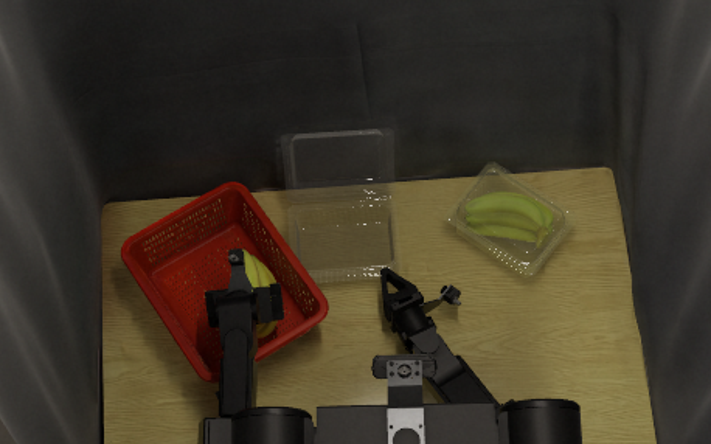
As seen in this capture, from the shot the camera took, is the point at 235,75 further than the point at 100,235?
No

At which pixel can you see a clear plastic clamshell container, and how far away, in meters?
(502, 213), 2.811 meters

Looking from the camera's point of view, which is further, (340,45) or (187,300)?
(187,300)

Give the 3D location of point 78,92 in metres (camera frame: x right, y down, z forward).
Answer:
(-0.478, -0.224, 2.599)

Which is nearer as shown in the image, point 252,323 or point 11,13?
point 11,13

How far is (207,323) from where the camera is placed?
282.6 centimetres

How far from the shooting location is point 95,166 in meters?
2.80

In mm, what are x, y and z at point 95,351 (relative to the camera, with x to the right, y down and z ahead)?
(-483, 241, 2785)

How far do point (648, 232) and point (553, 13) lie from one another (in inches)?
16.10

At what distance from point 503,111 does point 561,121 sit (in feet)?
0.38

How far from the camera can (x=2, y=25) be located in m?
2.18

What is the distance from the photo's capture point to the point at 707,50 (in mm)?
2092

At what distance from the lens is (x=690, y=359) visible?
2.39 meters

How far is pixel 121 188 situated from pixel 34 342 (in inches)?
26.90

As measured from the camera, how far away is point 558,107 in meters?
2.80

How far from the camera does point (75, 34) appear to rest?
247.0 cm

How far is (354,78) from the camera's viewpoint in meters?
2.67

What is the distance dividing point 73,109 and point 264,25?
1.221ft

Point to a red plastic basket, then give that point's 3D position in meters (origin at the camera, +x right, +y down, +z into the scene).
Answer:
(129, 256), at (-0.418, 0.065, 2.775)
